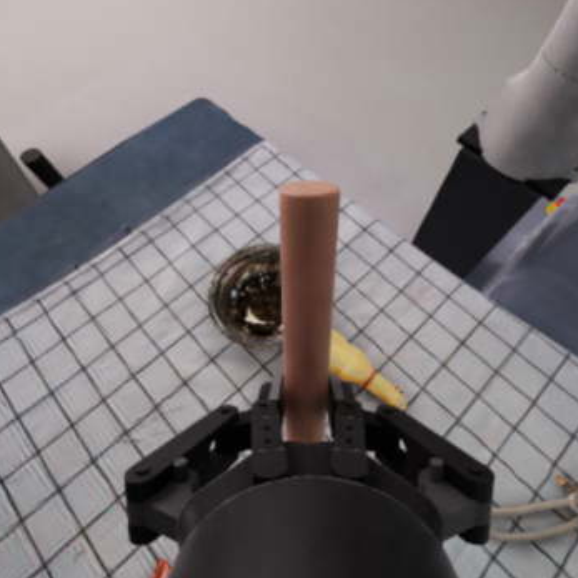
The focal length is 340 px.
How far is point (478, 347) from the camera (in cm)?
41.0
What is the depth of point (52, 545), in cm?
32.8
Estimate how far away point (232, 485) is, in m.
0.117
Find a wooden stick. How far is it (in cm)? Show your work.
Location: (303, 280)
Edges: (281, 311), (333, 311)
Size in pixels = 333 - 281 = 52 px
True size ≈ 2.5 cm
Distance from the camera = focal length · true size / size in pixels = 340 · 2.5 / 52 = 16.3 cm
